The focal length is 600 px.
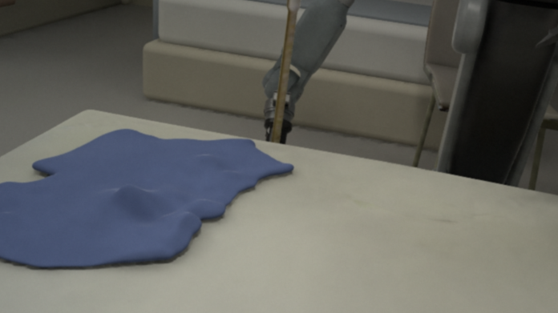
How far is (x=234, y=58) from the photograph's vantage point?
2.783 meters

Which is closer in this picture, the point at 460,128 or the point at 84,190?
the point at 84,190

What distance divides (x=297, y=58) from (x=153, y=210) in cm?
67.3

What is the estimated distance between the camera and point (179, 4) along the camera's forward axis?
9.149 feet

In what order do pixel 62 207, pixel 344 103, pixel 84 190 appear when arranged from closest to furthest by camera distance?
pixel 62 207, pixel 84 190, pixel 344 103

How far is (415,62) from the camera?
2600 millimetres

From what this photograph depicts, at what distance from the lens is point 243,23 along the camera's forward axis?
2742mm

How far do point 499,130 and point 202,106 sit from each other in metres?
1.780

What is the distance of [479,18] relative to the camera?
48.63 inches

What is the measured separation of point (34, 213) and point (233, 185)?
0.306m

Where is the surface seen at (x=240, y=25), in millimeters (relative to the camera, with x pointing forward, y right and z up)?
(2747, -171, 596)

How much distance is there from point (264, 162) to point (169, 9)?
1894mm

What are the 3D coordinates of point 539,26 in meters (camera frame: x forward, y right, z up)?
(1.195, 0.528, 0.266)

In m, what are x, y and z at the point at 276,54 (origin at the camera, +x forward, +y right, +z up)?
(2.756, -0.012, 0.465)

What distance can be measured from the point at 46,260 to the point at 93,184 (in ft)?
0.660

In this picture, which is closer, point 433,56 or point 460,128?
point 460,128

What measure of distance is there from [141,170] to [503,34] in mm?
770

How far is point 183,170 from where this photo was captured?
1045 millimetres

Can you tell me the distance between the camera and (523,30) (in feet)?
3.953

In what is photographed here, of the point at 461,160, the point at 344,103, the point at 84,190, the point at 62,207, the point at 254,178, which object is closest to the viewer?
the point at 62,207

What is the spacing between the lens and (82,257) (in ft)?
2.616

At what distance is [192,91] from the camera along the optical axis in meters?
2.877

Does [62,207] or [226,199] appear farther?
[226,199]
